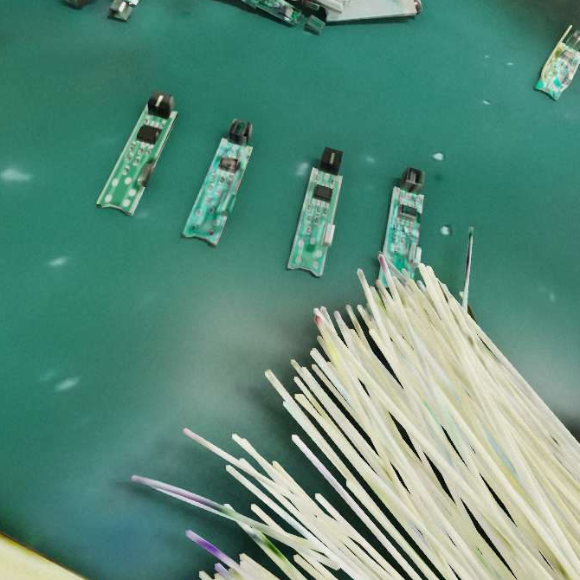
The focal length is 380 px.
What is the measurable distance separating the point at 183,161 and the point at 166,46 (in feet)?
0.144

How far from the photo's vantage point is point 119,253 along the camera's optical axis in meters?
0.085

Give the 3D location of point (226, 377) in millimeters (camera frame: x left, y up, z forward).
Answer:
(13, -19, 78)

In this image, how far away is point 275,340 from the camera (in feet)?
0.274

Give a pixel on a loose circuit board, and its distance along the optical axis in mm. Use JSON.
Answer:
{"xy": [144, 144], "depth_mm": 97}

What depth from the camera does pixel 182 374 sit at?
77 mm

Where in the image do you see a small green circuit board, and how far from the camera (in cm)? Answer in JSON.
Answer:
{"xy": [318, 241], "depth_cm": 9.4}

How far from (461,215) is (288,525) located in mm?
89

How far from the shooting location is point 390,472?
0.059m

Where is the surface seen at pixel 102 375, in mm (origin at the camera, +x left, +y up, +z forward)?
(38, -17, 74)

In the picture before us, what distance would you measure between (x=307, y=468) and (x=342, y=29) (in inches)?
5.42

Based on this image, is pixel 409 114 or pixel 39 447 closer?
pixel 39 447

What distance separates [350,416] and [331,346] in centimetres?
2.6

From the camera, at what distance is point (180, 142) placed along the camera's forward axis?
101 mm

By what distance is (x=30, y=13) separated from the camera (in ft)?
0.361

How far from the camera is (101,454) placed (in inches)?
2.71

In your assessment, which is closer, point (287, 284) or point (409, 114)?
point (287, 284)

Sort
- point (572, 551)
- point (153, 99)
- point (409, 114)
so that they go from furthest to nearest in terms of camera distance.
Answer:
1. point (409, 114)
2. point (153, 99)
3. point (572, 551)

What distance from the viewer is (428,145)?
0.117 m
